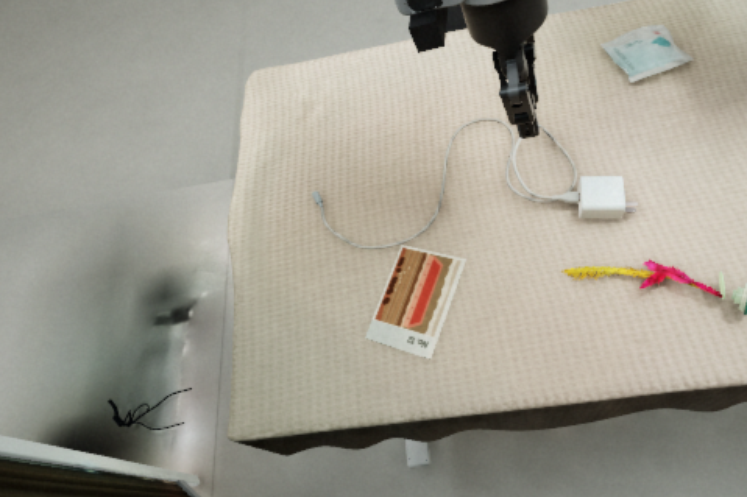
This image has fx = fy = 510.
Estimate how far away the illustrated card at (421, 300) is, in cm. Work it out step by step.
True size ~ 8.3 cm
Edges: (385, 288), (447, 310)
Size in pixels = sqrt((447 - 385)**2 + (310 - 288)**2) = 66 px
Depth = focal length * true size / size in pixels = 510 * 8.3 / 66 = 64.1 cm
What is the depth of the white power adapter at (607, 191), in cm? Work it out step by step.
True size ~ 5.4 cm
Edges: (607, 176), (607, 218)
Size in pixels = 218 - 176 = 42 px
Depth = focal length * true size / size in pixels = 510 * 5.4 / 42 = 65.6 cm
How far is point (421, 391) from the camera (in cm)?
57.4
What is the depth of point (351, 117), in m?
0.768
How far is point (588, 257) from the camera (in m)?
0.621
